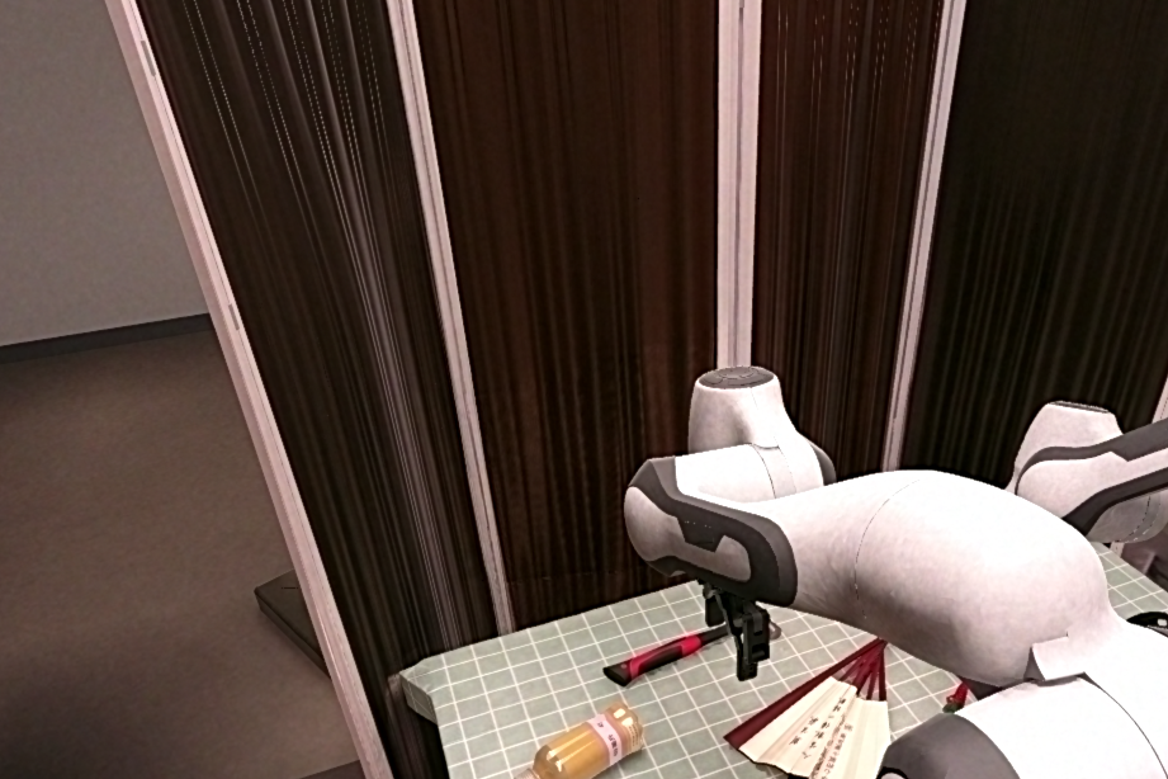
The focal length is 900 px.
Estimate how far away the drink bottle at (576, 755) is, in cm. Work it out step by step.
True size ≈ 15.0 cm
Edge pixels: (540, 778), (637, 720)
Size in pixels = sqrt((637 - 540)^2 + (778 - 720)^2) = 113 px
Depth = focal length * true size / size in pixels = 900 * 15.0 / 113 = 119.5 cm
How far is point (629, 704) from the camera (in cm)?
133.6
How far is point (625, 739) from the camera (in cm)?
122.6
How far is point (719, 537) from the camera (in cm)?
62.8
